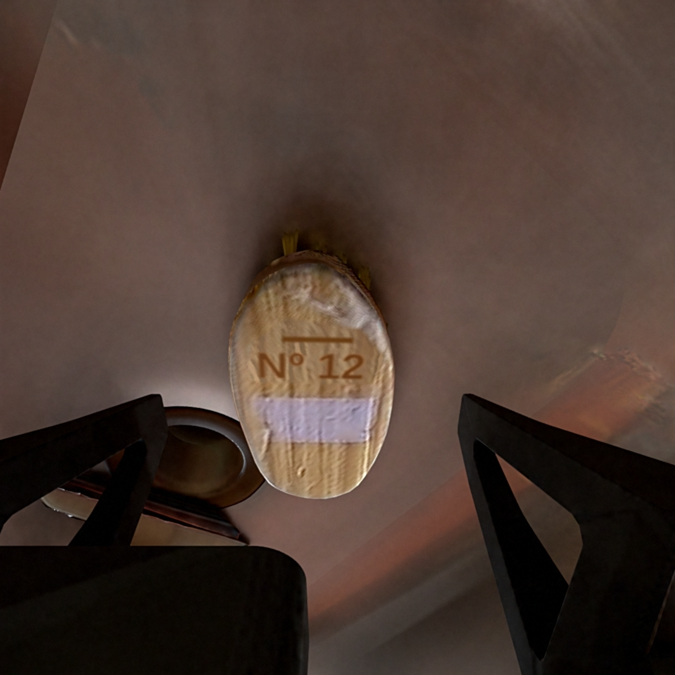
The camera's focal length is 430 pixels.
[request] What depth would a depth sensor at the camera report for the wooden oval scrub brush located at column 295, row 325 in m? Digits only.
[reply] 0.141
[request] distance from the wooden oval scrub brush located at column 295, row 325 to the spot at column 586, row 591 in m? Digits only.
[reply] 0.101
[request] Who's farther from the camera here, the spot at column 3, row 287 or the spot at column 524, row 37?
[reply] spot at column 3, row 287
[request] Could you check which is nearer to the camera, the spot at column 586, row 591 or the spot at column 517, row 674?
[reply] spot at column 586, row 591
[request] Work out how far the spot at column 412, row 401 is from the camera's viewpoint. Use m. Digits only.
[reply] 0.205
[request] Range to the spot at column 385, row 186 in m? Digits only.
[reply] 0.142
